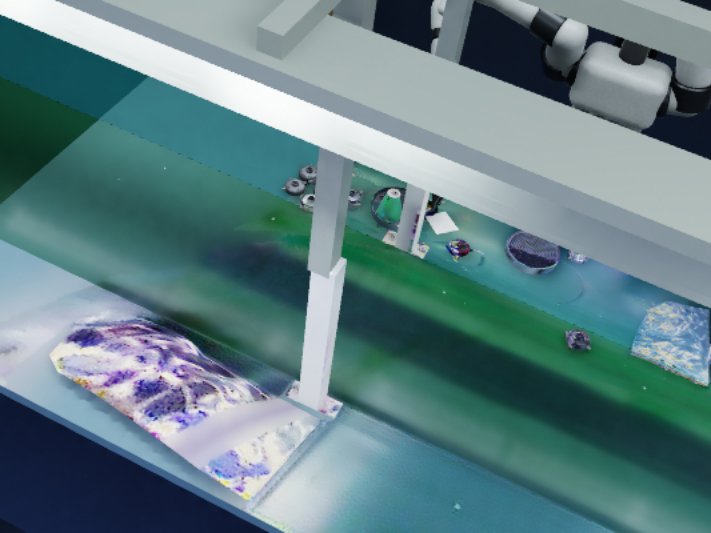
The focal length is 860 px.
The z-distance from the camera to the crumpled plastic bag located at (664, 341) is 1.92 metres.
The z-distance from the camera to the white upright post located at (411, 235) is 2.00 metres.
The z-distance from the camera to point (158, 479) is 2.40 metres.
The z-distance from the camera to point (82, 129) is 2.20 metres.
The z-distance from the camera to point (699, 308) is 2.01 metres.
